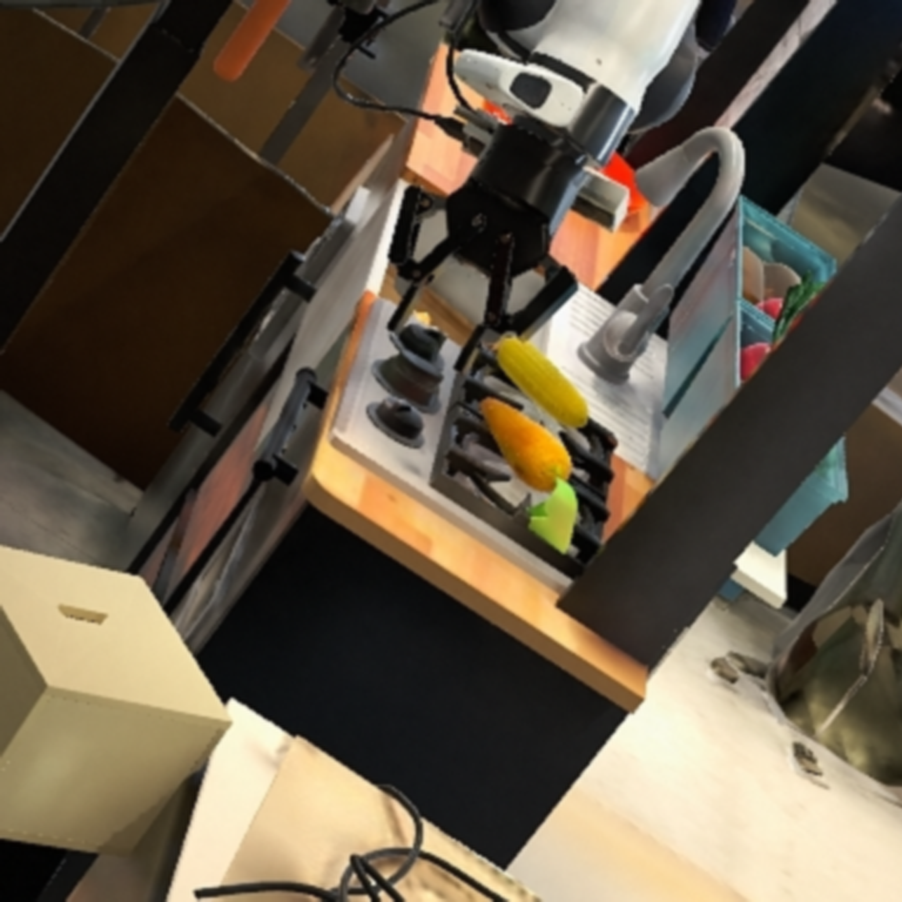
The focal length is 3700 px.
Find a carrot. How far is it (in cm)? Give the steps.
Pixel: (539, 459)
Edge pixels: (519, 478), (570, 457)
Apparent size = √((570 − 519)² + (478 − 457)²) = 55 px
True size ≈ 4.0 cm
Distance = focal length × true size / apparent size = 3700 × 4.0 / 55 = 269.1 cm
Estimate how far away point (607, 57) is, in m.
2.63
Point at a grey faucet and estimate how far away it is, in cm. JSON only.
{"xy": [656, 179], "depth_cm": 307.8}
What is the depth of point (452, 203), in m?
2.65
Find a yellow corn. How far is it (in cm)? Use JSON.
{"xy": [567, 407], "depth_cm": 278.0}
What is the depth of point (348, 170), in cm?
398.9
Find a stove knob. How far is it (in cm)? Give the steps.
Pixel: (412, 426)
Edge pixels: (380, 403), (422, 431)
Apparent size = √((422 − 380)² + (431 − 403)²) = 50 px
True size ≈ 3.5 cm
Distance = focal length × true size / apparent size = 3700 × 3.5 / 50 = 259.0 cm
